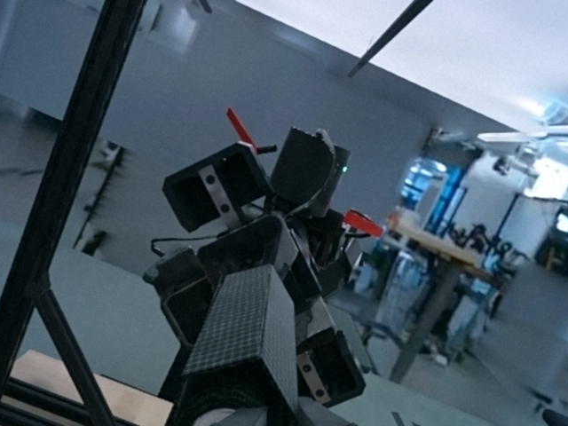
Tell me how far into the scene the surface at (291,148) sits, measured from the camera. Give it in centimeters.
36.3
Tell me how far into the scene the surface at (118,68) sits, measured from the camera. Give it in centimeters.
54.2
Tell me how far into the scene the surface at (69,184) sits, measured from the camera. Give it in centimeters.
55.9
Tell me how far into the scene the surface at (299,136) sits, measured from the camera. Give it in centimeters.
35.9
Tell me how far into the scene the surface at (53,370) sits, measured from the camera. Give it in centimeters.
75.9
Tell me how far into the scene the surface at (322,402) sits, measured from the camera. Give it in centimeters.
30.3
